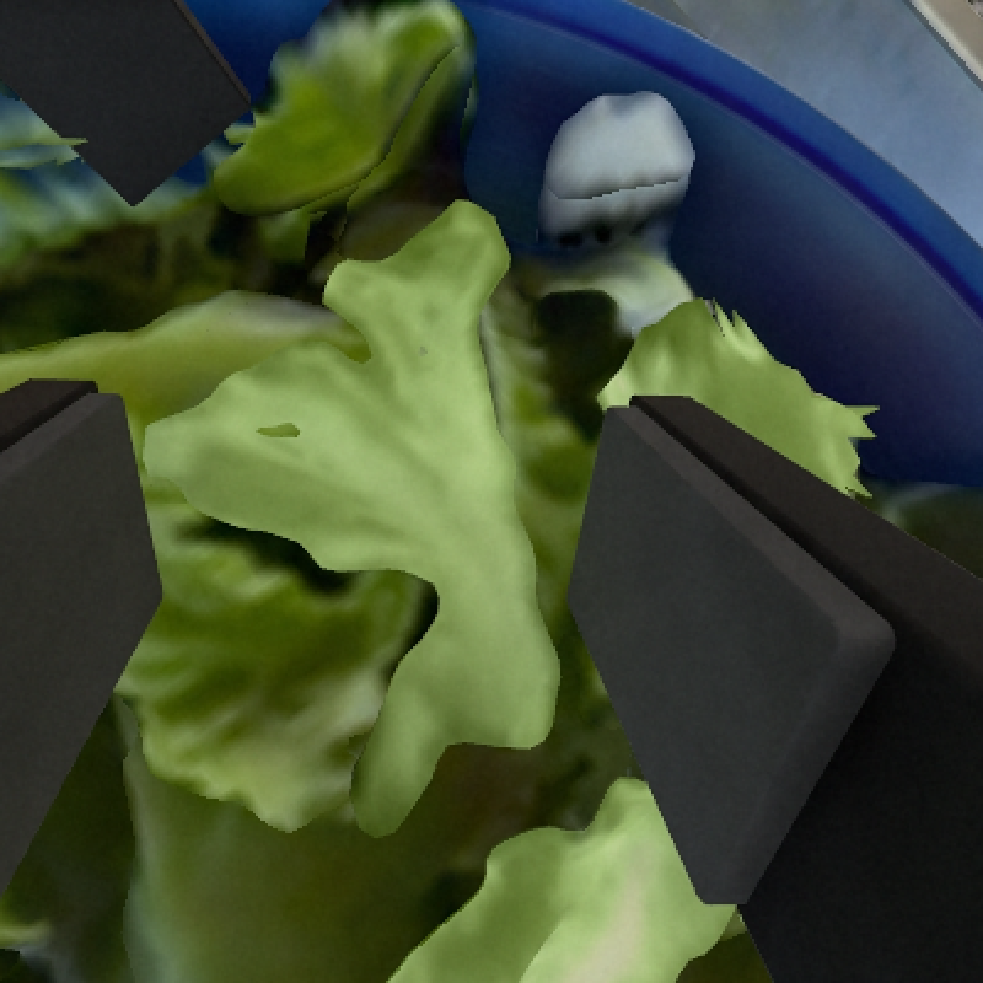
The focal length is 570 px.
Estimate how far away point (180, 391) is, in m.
0.080
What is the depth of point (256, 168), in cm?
9.5
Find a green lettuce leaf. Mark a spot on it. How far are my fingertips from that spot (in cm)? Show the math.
Where the fingertips would meet: at (368, 507), depth ≈ 6.6 cm
Green lettuce leaf: at (367, 431), depth ≈ 8.0 cm
Forward = object depth - fingertip depth = 8.0 - 6.6 = 1.4 cm
Right of the fingertips ≈ -0.1 cm
Down from the fingertips ≈ -1.0 cm
Distance = √(forward² + right² + down²) = √(1.4² + (-0.1)² + (-1.0)²) = 1.7 cm
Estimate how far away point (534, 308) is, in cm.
10.1
